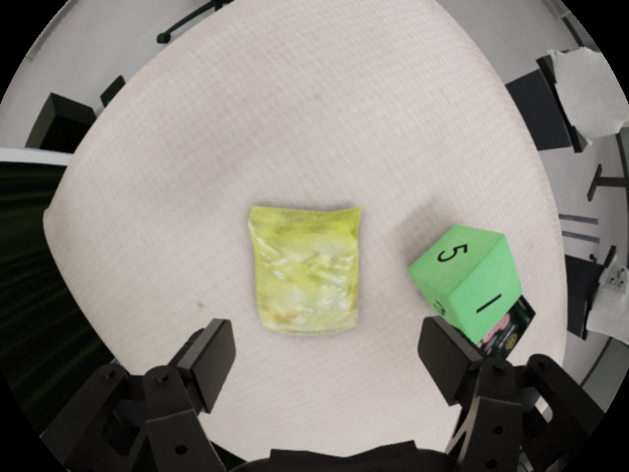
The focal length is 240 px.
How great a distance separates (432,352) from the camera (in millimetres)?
80

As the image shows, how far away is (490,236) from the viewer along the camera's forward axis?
14.5 centimetres

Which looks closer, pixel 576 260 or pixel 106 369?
pixel 106 369

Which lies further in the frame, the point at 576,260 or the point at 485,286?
the point at 576,260

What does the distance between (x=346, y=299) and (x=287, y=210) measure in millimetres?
85

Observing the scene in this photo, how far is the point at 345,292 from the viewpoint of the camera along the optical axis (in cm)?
18.2

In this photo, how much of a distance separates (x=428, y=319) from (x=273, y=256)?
12.1cm

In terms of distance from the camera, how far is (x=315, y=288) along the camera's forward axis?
0.581 feet

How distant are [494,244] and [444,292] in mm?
53

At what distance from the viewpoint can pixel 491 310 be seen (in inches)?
5.62

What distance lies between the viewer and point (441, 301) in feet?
0.518

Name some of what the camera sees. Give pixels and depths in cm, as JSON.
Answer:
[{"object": "green number cube", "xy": [468, 256], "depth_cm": 14.9}, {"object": "yellow green snack bag", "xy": [323, 252], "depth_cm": 17.7}]

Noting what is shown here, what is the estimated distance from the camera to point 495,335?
0.186 meters

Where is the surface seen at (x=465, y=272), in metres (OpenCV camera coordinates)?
(0.106, 0.025, 0.140)

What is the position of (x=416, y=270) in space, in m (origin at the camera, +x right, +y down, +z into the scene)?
(0.088, 0.030, 0.189)

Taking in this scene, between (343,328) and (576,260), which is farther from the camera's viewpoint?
(576,260)

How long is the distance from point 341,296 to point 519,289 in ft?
0.520

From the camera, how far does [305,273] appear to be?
177 mm
